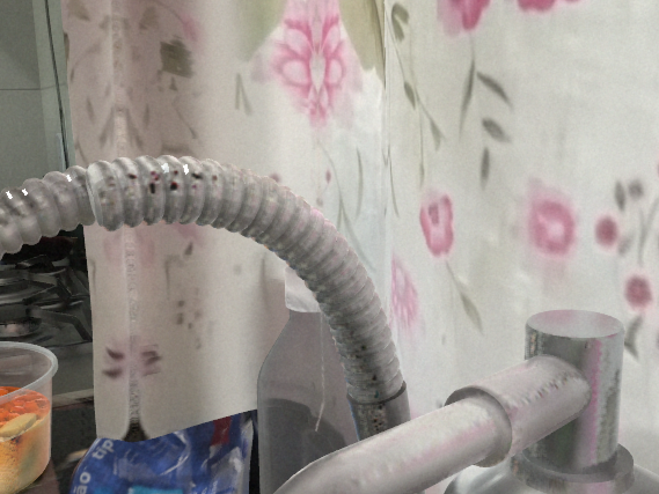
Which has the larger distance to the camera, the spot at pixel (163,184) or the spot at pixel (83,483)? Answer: spot at pixel (83,483)
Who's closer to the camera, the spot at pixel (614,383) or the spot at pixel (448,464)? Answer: spot at pixel (448,464)
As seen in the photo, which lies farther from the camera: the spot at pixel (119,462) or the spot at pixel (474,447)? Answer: spot at pixel (119,462)
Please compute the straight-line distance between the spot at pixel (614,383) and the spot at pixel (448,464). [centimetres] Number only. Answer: 6.2
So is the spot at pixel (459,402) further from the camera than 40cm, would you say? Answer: No
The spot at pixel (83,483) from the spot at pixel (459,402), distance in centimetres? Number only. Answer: 47.9
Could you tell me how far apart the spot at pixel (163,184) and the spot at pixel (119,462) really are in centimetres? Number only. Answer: 44.2
